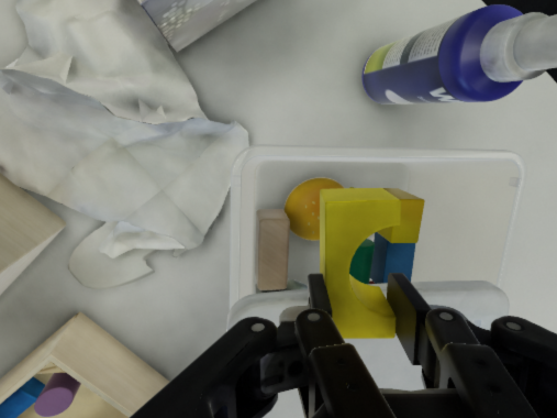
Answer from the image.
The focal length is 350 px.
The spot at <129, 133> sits 11 inches from the camera.
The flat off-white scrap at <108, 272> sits 13 inches from the camera.
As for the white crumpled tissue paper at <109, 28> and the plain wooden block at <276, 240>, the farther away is the plain wooden block.
